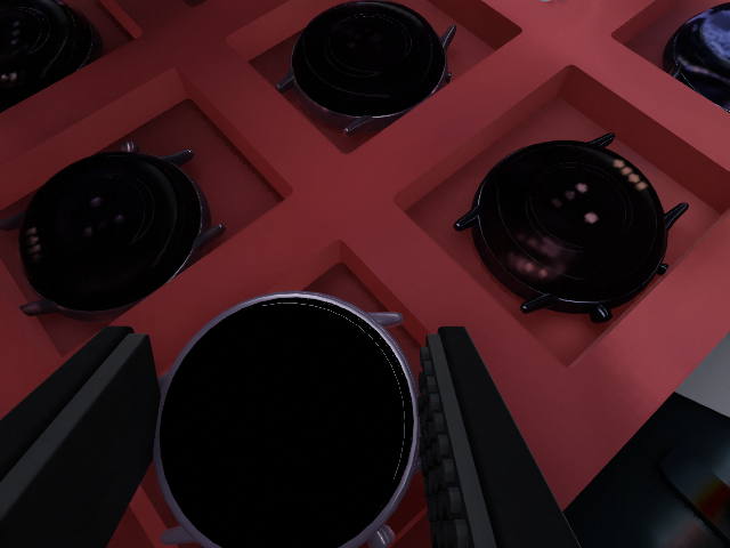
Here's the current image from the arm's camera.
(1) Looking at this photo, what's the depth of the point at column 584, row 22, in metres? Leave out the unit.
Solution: 0.136
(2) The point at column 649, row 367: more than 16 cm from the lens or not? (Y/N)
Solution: N
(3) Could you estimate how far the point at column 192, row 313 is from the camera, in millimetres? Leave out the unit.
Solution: 104
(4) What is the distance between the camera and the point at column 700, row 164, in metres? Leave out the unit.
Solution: 0.119
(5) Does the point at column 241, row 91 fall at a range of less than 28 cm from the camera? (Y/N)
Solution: Y
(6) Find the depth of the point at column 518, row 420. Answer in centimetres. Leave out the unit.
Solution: 9.4
